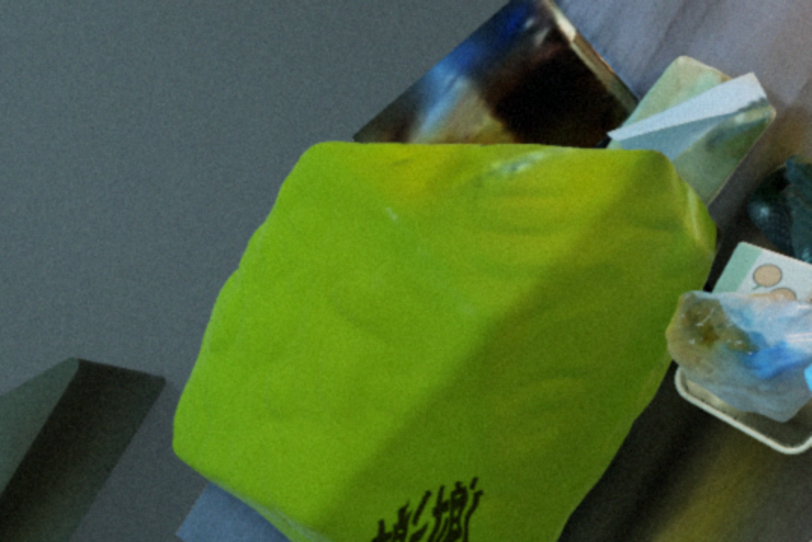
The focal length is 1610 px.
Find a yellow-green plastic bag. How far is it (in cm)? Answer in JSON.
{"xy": [463, 274], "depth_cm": 110.4}
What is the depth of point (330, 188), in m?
1.19
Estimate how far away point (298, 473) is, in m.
1.21
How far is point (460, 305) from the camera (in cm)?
110.0
